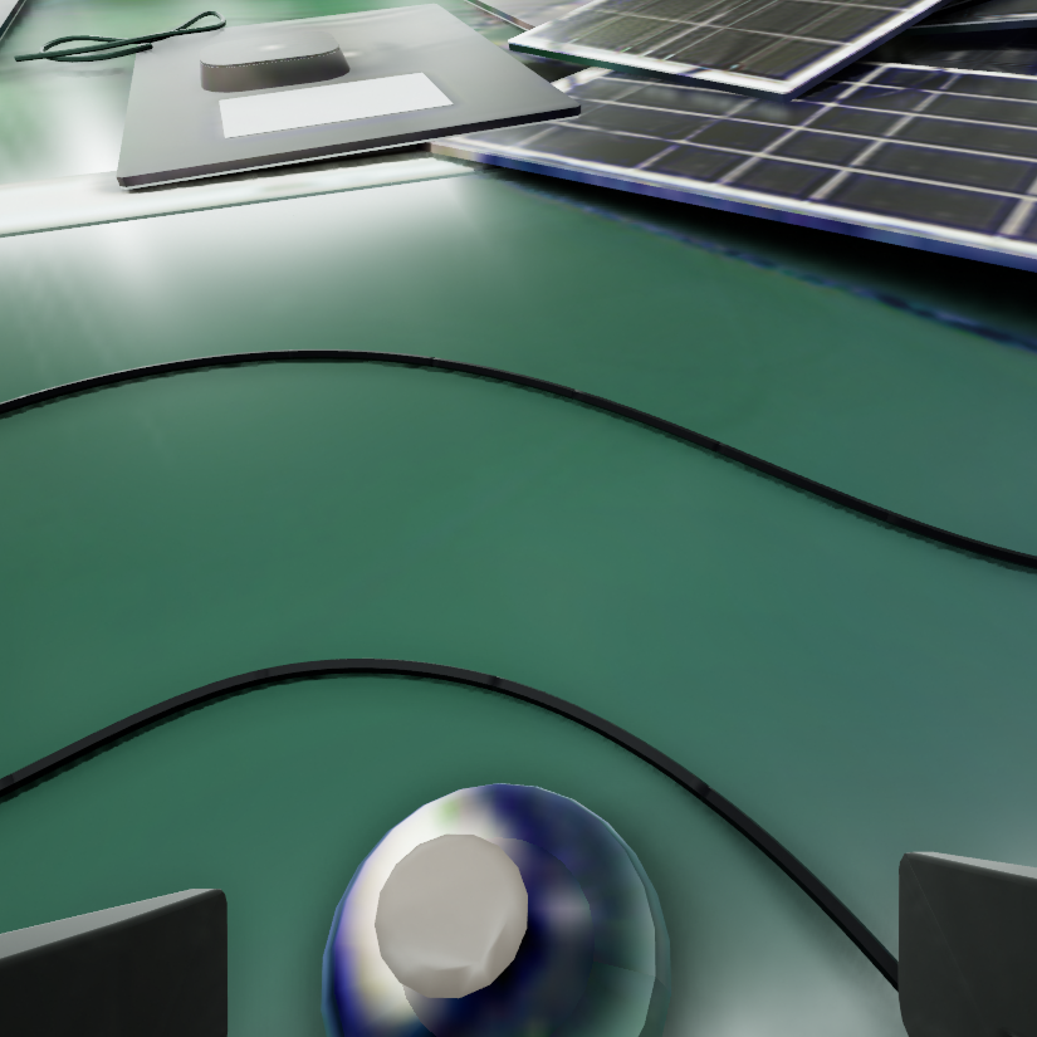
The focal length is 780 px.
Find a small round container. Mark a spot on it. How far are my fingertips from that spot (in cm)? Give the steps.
Where the fingertips would meet: pixel (563, 947), depth ≈ 6.7 cm
Small round container: pixel (548, 905), depth ≈ 8.2 cm
Forward = object depth - fingertip depth = 8.2 - 6.7 = 1.5 cm
Right of the fingertips ≈ -0.1 cm
Down from the fingertips ≈ 0.4 cm
Total distance = √(forward² + right² + down²) = √(1.5² + (-0.1)² + 0.4²) = 1.6 cm
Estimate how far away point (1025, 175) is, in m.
0.229
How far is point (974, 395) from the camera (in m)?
0.183
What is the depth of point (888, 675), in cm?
12.6
